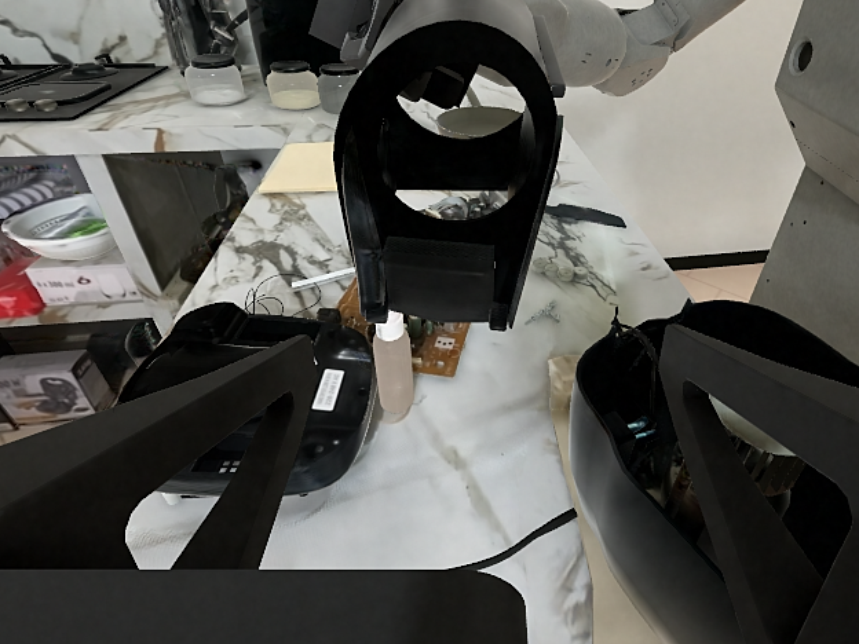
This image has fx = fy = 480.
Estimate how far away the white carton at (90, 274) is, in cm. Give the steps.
Physical size ≈ 25.3 cm
Edge pixels: (30, 281), (130, 271)
Apparent size = √((130 - 30)² + (281 - 271)²) = 100 px
Depth = focal length · physical size / apparent size = 480 · 25.3 / 100 = 121.4 cm
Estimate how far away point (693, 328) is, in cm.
36.4
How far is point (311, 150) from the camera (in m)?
0.95
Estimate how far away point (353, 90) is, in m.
0.16
